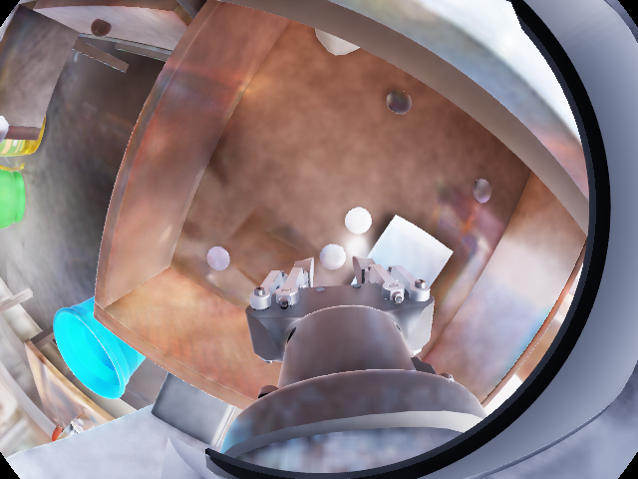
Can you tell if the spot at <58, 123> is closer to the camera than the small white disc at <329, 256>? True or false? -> false
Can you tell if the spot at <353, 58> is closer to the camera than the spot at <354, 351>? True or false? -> false
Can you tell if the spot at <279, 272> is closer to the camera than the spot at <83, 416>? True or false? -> true
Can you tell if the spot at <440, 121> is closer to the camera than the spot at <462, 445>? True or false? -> false
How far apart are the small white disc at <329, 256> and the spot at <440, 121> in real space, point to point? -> 17.3 centimeters
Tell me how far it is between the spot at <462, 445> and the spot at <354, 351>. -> 5.8 centimeters
